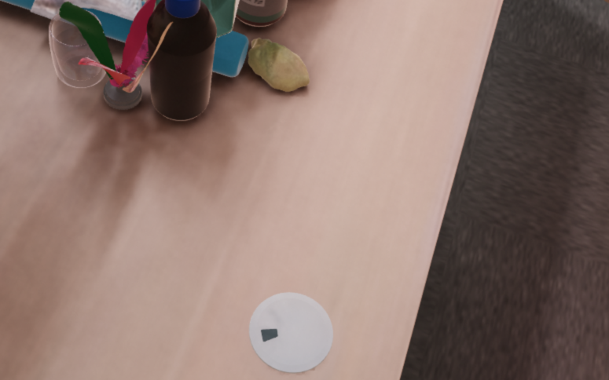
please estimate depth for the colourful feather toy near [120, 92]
80.5 cm.
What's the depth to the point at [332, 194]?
79.5 cm.
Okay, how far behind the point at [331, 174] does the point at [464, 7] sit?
14.3 cm.
